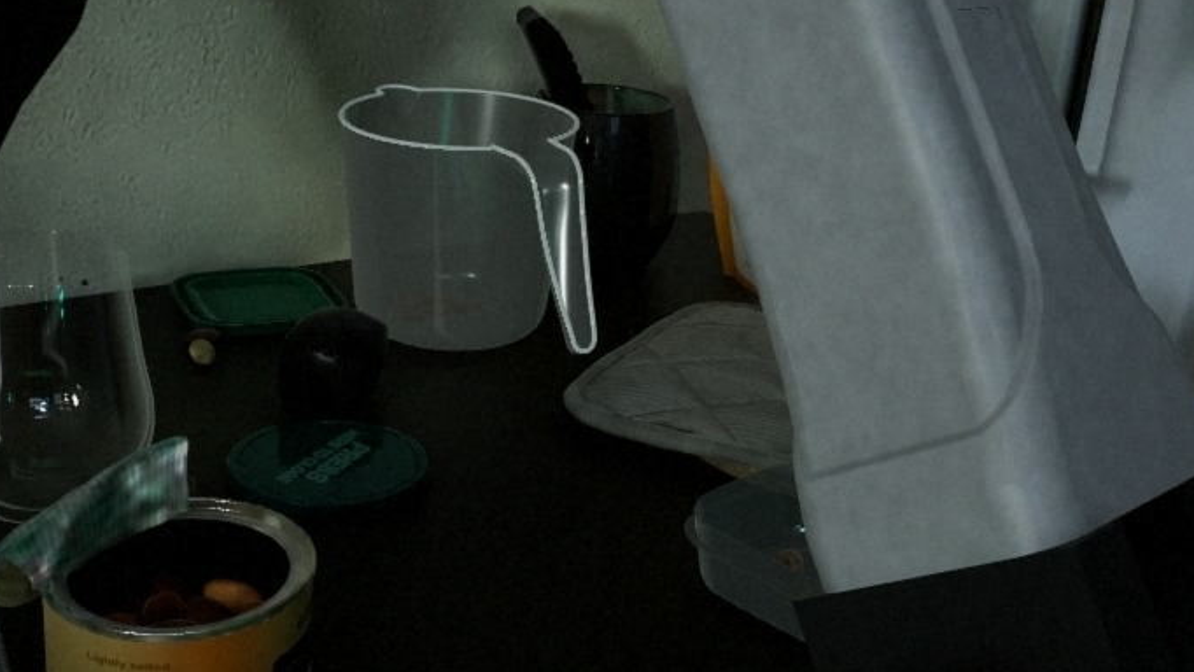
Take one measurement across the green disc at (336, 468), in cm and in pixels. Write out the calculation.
Real size ~ 8.7 cm
Edge pixels: (228, 468), (428, 468)
Apparent size = 428 - 228 = 200 px
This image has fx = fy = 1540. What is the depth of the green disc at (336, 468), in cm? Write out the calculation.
Distance from the camera = focal length * real size / apparent size = 1540 * 8.7 / 200 = 67.0 cm
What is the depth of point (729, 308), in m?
0.889
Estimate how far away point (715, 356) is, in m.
0.803
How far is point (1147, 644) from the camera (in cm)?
24.4
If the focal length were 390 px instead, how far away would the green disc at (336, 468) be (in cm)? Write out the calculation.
Distance from the camera = focal length * real size / apparent size = 390 * 8.7 / 200 = 17.0 cm
